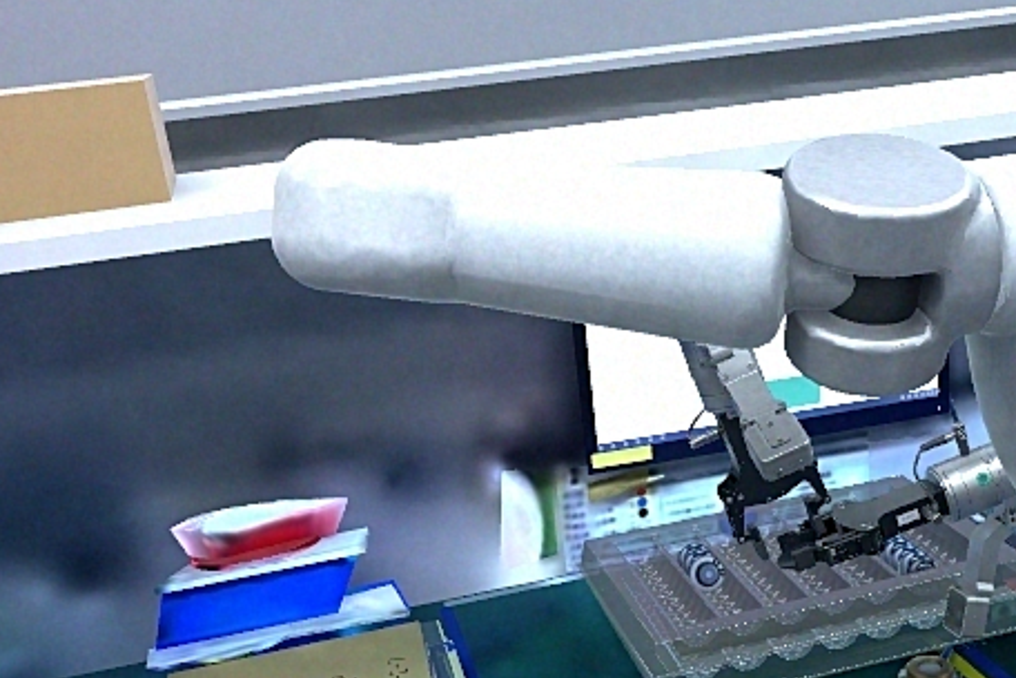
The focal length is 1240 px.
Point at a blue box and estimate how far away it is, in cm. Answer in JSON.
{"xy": [326, 585], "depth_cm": 130.5}
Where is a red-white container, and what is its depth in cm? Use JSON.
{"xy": [286, 525], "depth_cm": 132.1}
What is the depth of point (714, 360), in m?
0.993
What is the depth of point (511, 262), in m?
0.704
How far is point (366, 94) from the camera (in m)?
2.546
